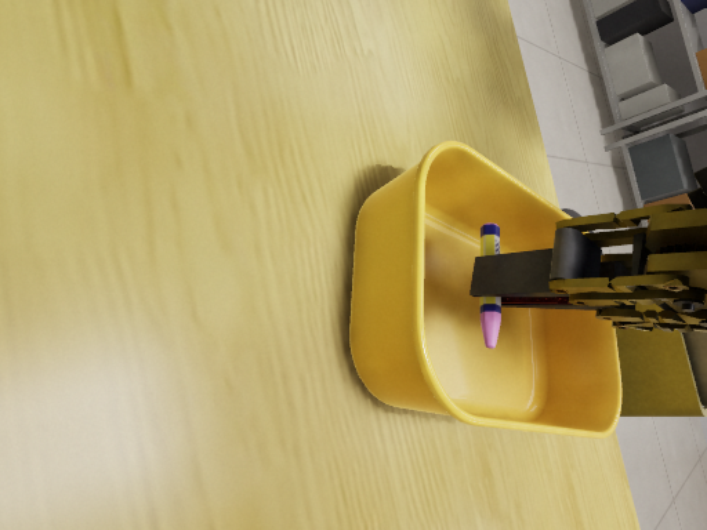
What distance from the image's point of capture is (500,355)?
401mm

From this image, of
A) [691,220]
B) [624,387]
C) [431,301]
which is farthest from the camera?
[624,387]

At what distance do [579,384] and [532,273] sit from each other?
19.6cm

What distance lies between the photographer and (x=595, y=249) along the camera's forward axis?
0.795ft

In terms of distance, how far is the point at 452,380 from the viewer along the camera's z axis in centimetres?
35.3

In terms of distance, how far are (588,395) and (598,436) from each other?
0.058 m

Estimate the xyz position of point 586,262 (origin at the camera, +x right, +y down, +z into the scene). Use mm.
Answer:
(106, -1, 235)

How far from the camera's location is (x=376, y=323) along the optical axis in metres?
0.274

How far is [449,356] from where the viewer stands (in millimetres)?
356

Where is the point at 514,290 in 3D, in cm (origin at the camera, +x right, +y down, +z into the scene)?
(8.4, 1.3, 26.8)

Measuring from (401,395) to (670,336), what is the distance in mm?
405

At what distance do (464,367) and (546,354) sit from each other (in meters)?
0.110

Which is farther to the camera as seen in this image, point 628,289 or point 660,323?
point 660,323

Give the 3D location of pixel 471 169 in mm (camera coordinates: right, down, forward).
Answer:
(75, -61, 326)

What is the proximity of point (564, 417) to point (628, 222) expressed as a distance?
0.755 feet

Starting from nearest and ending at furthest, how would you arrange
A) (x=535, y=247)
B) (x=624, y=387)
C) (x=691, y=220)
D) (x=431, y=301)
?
(x=691, y=220), (x=431, y=301), (x=535, y=247), (x=624, y=387)

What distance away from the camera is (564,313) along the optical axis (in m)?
0.436

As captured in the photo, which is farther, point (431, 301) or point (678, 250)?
point (431, 301)

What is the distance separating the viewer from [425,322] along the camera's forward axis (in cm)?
34.6

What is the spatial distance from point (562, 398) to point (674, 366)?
208 mm

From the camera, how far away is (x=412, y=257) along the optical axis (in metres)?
0.262

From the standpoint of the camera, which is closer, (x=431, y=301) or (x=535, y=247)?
(x=431, y=301)

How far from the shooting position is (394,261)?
274 mm
